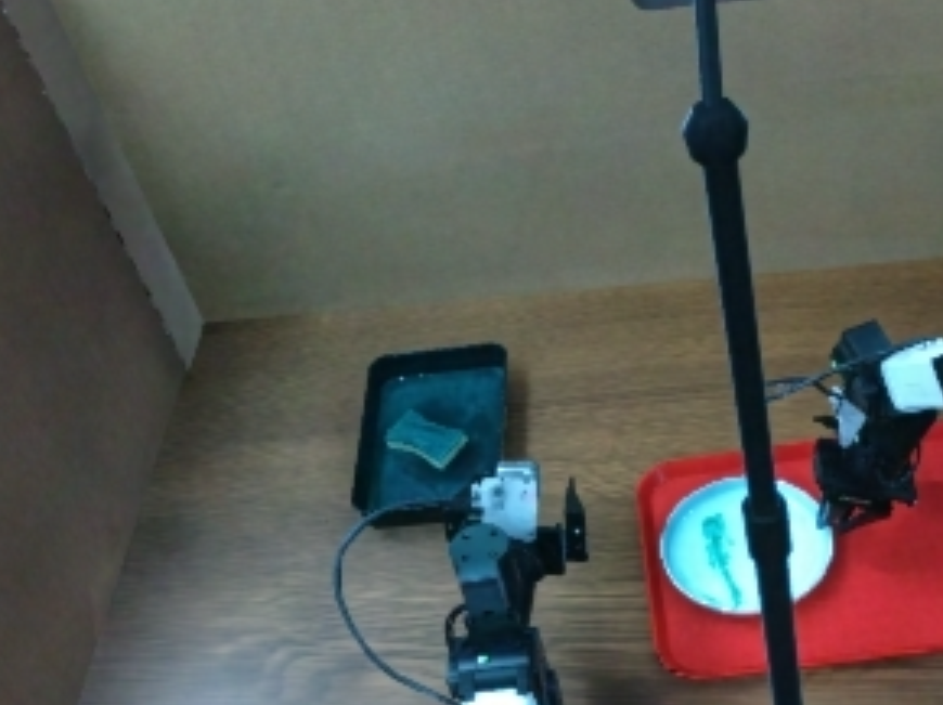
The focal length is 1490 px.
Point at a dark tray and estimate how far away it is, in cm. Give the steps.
Pixel: (434, 384)
Edge pixels: (361, 428), (504, 428)
Size in the image = 504 - 361 = 143 px
True size ~ 18.1 cm
Distance from the camera = focal length * true size / size in the image = 1490 * 18.1 / 143 = 188.6 cm
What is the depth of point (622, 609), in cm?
165.0
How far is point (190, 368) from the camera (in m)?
2.10
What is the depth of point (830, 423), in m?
1.60
